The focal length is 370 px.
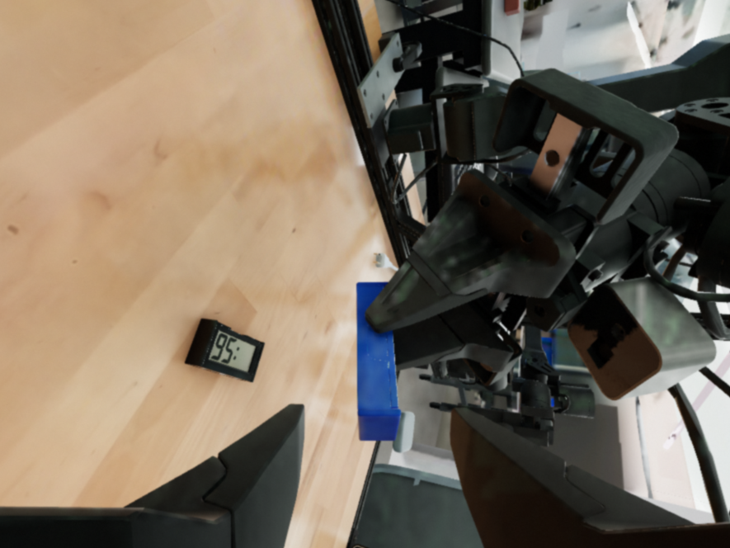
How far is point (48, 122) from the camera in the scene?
0.179 meters

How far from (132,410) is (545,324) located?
0.240 metres

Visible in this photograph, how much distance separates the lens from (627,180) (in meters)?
0.119

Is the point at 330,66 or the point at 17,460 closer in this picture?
the point at 17,460

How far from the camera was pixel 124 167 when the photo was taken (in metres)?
0.214

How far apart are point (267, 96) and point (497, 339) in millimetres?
280

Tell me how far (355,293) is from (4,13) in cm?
40.0

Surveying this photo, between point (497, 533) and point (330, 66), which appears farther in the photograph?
point (330, 66)

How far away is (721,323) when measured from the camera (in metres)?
0.206

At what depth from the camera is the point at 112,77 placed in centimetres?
20.6

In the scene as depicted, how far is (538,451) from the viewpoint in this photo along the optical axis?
74 millimetres

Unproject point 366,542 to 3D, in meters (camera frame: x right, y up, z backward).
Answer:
(0.003, -0.855, -1.179)

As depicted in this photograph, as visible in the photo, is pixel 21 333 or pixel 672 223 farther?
pixel 672 223

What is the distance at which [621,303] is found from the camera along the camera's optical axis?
0.526ft

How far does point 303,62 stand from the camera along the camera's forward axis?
379mm

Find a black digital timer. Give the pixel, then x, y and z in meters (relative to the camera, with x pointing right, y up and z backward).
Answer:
(209, 339), at (-0.109, -0.046, -0.256)

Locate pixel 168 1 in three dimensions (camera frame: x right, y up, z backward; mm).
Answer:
(-127, 176, -237)

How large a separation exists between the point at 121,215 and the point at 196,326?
0.091 m
